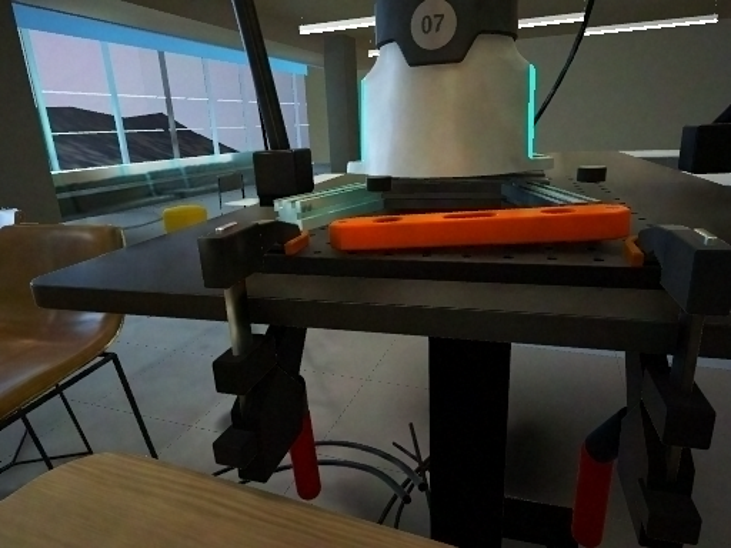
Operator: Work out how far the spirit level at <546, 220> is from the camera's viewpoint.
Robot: 29.3 cm
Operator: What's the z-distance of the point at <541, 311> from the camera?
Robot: 24.5 cm
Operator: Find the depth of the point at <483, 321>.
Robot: 25.3 cm
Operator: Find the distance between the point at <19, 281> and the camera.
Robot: 126.7 cm
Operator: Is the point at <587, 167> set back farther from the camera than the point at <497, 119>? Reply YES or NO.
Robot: NO
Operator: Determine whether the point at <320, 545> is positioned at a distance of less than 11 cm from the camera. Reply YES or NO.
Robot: NO
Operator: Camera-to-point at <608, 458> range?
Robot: 32.3 cm
